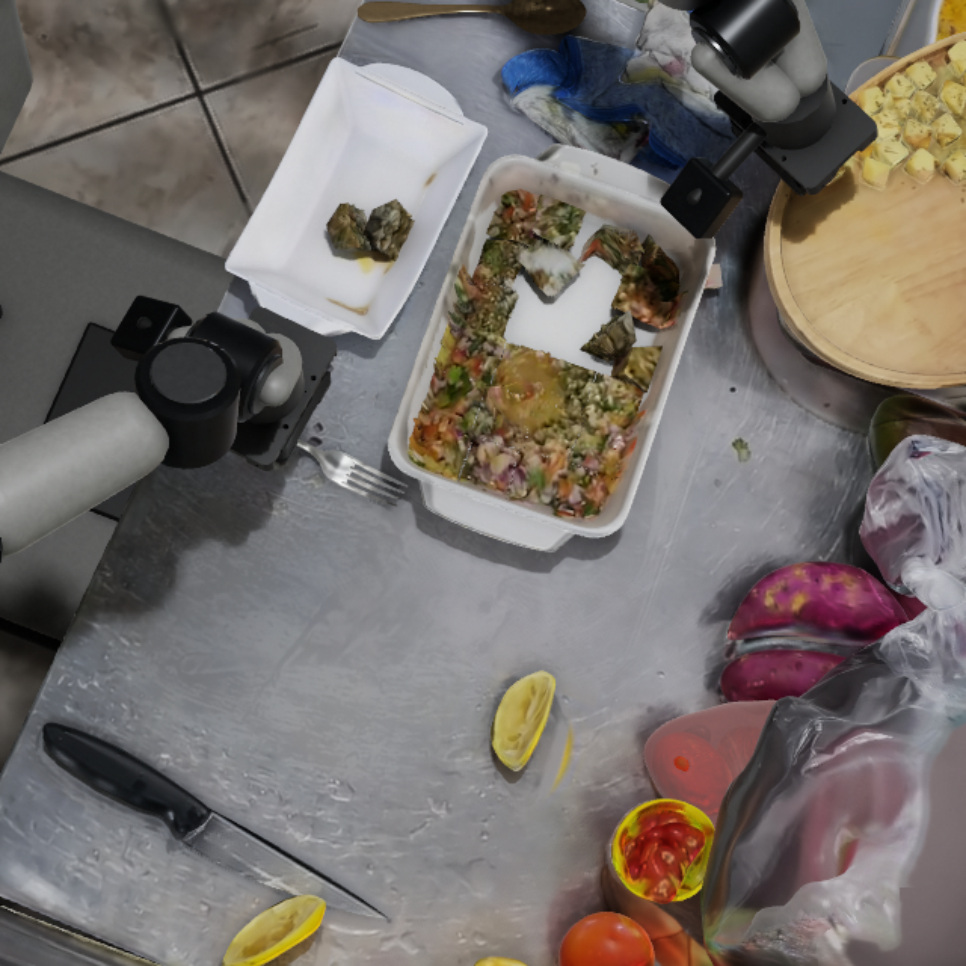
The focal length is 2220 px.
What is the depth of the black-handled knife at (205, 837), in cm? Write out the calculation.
True size ~ 3.1 cm
Edges: (197, 851), (220, 813)
Size in pixels = sqrt((220 - 197)**2 + (851 - 813)**2) = 44 px
Depth = focal length * true size / size in pixels = 2220 * 3.1 / 44 = 156.4 cm
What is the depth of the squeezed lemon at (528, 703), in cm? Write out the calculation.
True size ~ 7.2 cm
Edges: (501, 759), (544, 671)
Size in pixels = sqrt((544 - 501)**2 + (759 - 671)**2) = 98 px
Depth = focal length * true size / size in pixels = 2220 * 7.2 / 98 = 163.1 cm
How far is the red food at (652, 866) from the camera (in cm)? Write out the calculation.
True size ~ 6.0 cm
Edges: (636, 895), (678, 822)
Size in pixels = sqrt((678 - 636)**2 + (895 - 822)**2) = 84 px
Depth = focal length * true size / size in pixels = 2220 * 6.0 / 84 = 158.6 cm
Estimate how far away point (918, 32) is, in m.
1.90
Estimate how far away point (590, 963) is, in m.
1.58
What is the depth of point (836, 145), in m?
1.51
